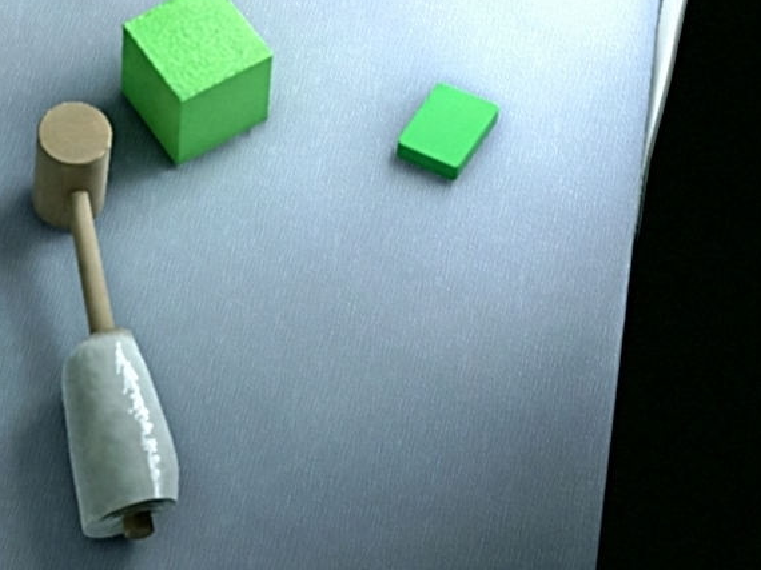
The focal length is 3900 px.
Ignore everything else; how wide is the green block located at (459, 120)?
4 centimetres
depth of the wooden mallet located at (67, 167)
200 centimetres
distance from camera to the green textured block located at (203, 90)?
204 centimetres
